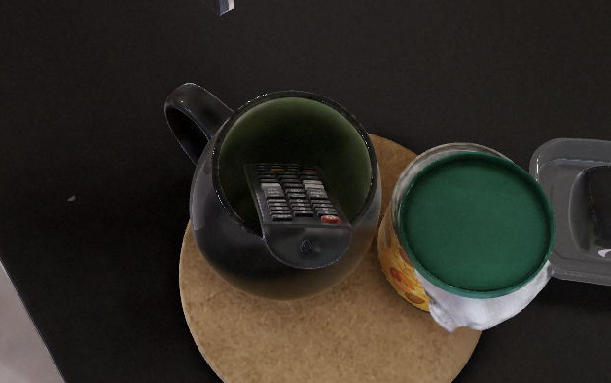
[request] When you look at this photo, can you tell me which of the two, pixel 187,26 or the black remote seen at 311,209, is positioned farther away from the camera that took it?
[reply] pixel 187,26
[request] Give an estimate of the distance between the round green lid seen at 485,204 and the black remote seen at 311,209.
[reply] 13.4cm
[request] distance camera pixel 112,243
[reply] 97.3cm
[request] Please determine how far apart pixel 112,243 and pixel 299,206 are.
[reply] 17.7cm
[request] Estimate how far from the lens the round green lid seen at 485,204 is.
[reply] 92.3cm
